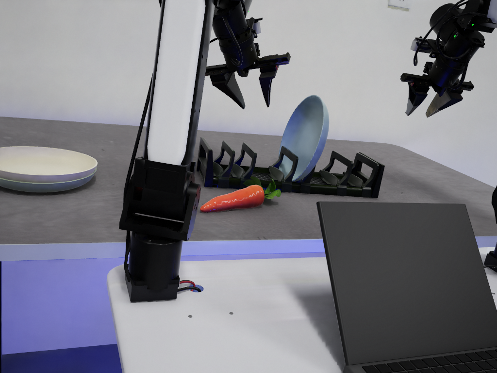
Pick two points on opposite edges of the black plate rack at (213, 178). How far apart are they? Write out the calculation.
Real size: about 40.9 cm
Opposite edges: (197, 161), (381, 178)
Size in pixels = sqrt((381 - 197)^2 + (178 - 161)^2) = 185 px
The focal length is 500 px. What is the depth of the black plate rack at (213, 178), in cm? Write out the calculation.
Depth = focal length * real size / size in pixels = 500 * 40.9 / 185 = 110.5 cm
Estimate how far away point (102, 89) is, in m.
1.376
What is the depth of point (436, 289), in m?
0.576
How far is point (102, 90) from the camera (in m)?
1.378
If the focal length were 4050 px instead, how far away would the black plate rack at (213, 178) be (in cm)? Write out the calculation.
Depth = focal length * real size / size in pixels = 4050 * 40.9 / 185 = 895.4 cm
